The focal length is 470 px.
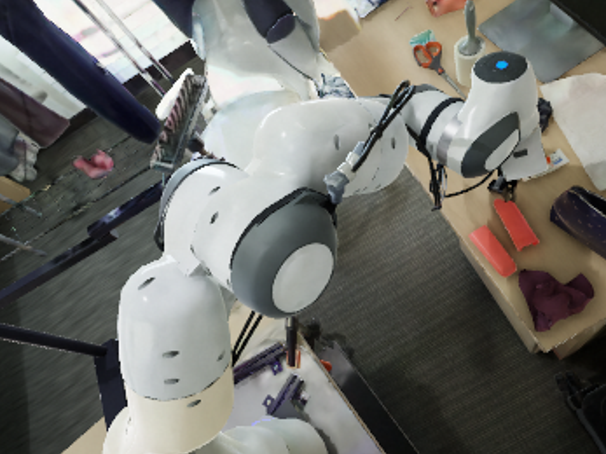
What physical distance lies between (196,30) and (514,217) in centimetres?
108.2

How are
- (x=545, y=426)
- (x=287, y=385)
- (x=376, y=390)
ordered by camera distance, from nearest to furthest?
(x=287, y=385) → (x=545, y=426) → (x=376, y=390)

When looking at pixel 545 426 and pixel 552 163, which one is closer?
pixel 552 163

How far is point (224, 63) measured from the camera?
158.4 centimetres

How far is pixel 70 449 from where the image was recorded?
3.667 feet

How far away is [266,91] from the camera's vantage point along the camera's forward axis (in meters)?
1.726

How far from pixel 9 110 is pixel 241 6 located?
1.078 m

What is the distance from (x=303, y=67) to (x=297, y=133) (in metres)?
1.004

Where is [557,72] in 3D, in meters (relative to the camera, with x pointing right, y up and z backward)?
(0.574, 0.351, -1.038)

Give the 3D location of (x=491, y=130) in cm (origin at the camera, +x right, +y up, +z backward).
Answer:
(25.8, 13.5, -63.9)

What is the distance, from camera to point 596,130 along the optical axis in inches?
38.17

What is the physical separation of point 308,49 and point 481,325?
42.28 inches

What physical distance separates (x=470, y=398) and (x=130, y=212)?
1274 mm

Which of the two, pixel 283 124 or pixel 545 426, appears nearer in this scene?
pixel 283 124

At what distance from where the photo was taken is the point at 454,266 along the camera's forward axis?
173.7 cm

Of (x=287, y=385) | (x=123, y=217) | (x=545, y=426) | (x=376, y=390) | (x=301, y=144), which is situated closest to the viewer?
(x=301, y=144)

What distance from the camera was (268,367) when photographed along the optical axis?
101.1 cm

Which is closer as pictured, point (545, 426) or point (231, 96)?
point (545, 426)

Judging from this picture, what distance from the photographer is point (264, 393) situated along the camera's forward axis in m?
0.994

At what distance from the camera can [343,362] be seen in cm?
166.9

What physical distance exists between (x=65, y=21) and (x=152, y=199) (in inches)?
54.05

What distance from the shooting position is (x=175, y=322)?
423 mm

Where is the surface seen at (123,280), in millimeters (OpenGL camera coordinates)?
(-845, -241, -2243)
